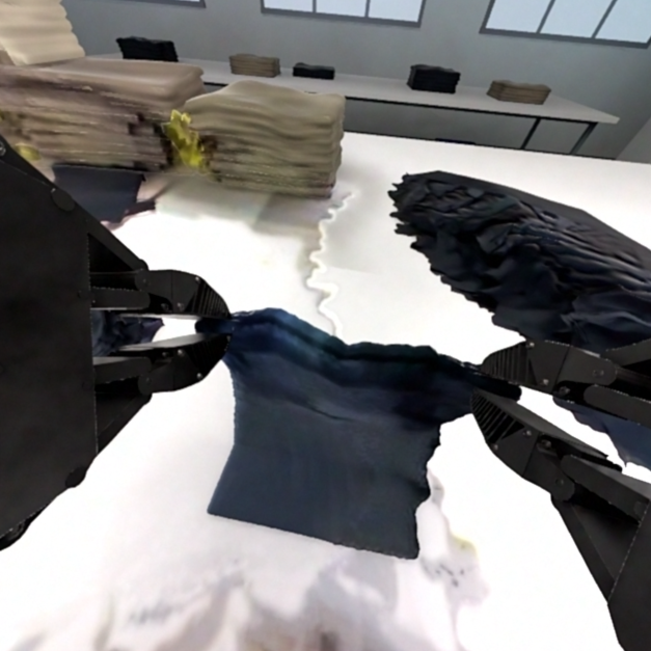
(1) Check which of pixel (429, 350) and pixel (233, 452) is farther from the camera. Use a full sentence.
Solution: Depth comparison of pixel (429, 350) and pixel (233, 452): the farther is pixel (233, 452).
(2) What's the distance from my viewpoint to pixel (221, 167)? Use a full sentence.
Solution: The depth of pixel (221, 167) is 77.6 cm.
(3) Taking depth into account, what's the distance between pixel (233, 452) and pixel (492, 258)? Use a full sentence.
Solution: distance from pixel (233, 452) to pixel (492, 258) is roughly 62.3 cm
(4) how much behind pixel (471, 379) is pixel (397, 549)
Use a full sentence.
Solution: In this image, pixel (397, 549) is behind pixel (471, 379) by roughly 9.5 cm.
